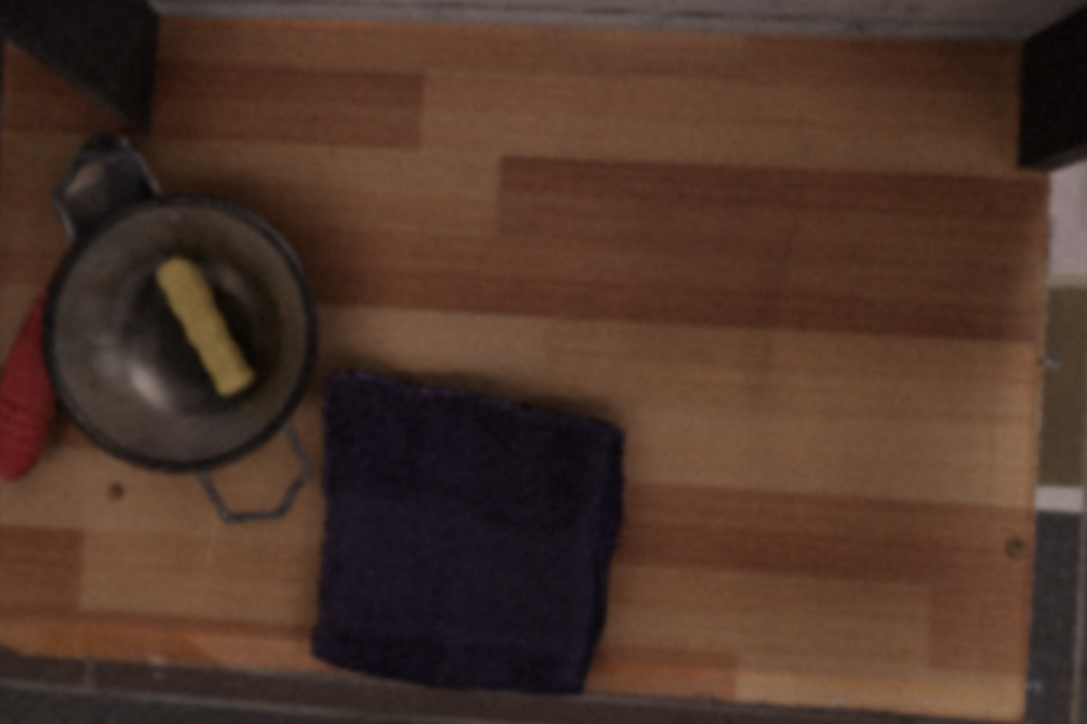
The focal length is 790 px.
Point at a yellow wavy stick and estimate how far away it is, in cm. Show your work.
Location: (215, 349)
Edges: (171, 259), (238, 389)
Apparent size = sqrt((238 - 171)^2 + (389 - 259)^2) = 146 px
True size ≈ 5.3 cm
Distance = focal length * true size / apparent size = 790 * 5.3 / 146 = 28.7 cm
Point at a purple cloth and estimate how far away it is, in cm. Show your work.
Location: (498, 576)
Edges: (448, 687), (481, 393)
Apparent size = sqrt((481 - 448)^2 + (687 - 393)^2) = 296 px
True size ≈ 10.6 cm
Distance = focal length * true size / apparent size = 790 * 10.6 / 296 = 28.3 cm
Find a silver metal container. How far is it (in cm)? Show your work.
Location: (118, 404)
Edges: (42, 328), (317, 343)
Apparent size = sqrt((317 - 42)^2 + (343 - 328)^2) = 275 px
True size ≈ 9.7 cm
Distance = focal length * true size / apparent size = 790 * 9.7 / 275 = 27.9 cm
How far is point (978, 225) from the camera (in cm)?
29.1
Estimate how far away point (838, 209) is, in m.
0.293
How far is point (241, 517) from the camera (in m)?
0.272
